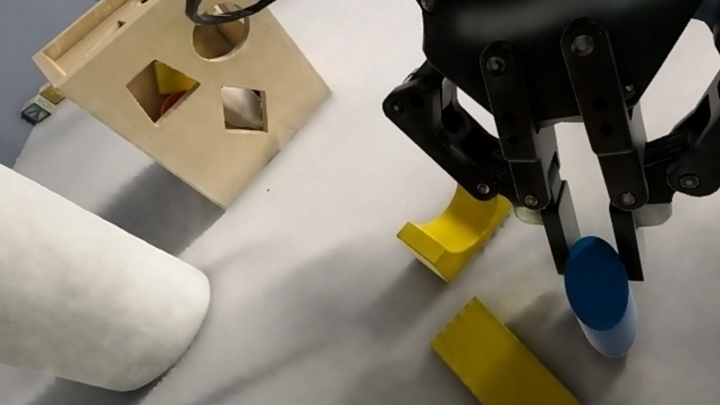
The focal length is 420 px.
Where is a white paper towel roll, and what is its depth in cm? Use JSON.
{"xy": [8, 241], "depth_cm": 19.8}
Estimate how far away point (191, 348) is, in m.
0.28
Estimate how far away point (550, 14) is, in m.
0.12
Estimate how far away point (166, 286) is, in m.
0.26
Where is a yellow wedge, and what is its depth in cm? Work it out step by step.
Position in the image: (472, 334)
Edges: (481, 402), (532, 354)
Size in pixels = sqrt((532 - 481)^2 + (402 - 354)^2) = 70 px
True size ≈ 2.9 cm
Depth = focal length * true size / size in pixels = 420 * 2.9 / 70 = 17.4 cm
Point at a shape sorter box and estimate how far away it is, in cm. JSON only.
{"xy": [92, 72], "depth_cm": 25.8}
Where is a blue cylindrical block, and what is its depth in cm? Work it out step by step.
Position in the image: (604, 296)
Edges: (583, 237), (617, 357)
Size in pixels = sqrt((617 - 583)^2 + (357 - 237)^2) = 125 px
True size ≈ 4.8 cm
Depth = focal length * true size / size in pixels = 420 * 4.8 / 125 = 16.1 cm
